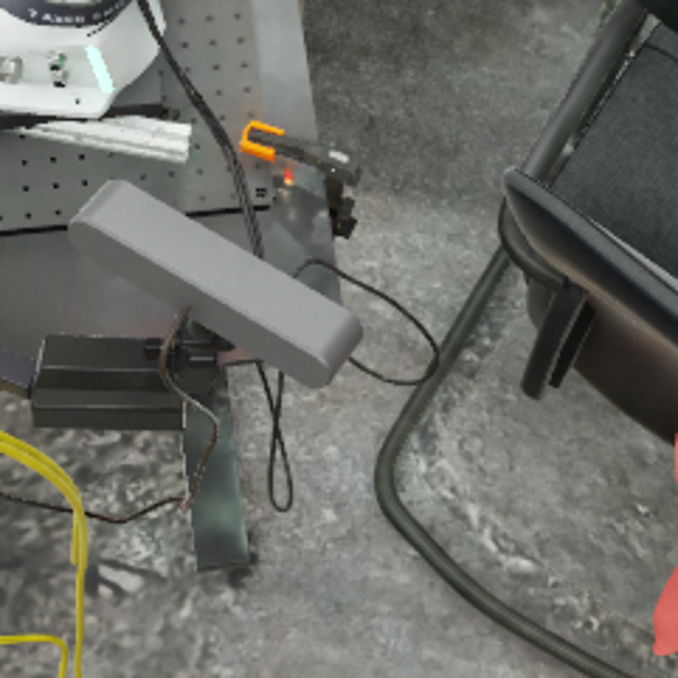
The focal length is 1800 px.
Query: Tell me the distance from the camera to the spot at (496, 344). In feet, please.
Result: 7.7 feet
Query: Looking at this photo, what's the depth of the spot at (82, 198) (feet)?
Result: 5.1 feet
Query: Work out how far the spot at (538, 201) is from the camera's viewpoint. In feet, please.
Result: 4.6 feet
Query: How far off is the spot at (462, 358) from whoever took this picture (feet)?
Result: 7.7 feet
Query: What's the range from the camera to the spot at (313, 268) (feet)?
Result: 5.1 feet
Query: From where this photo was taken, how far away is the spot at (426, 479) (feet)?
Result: 7.5 feet
